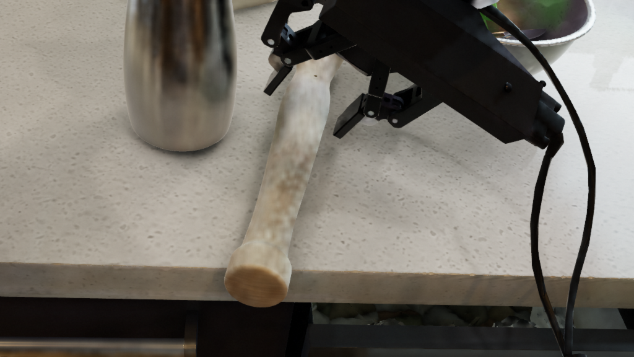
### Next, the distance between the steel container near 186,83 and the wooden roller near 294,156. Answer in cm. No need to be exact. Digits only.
9

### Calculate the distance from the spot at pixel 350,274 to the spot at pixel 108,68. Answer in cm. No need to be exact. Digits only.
29

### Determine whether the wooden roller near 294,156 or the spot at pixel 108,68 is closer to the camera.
wooden roller near 294,156

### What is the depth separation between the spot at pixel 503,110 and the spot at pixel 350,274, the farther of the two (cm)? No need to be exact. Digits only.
9

